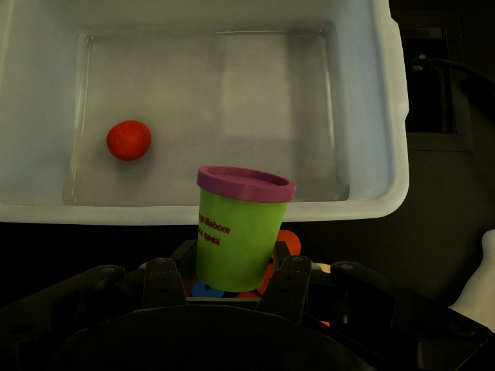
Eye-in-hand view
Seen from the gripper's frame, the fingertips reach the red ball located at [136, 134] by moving 0.107 meters left, 0.080 meters up and 0.153 meters forward.
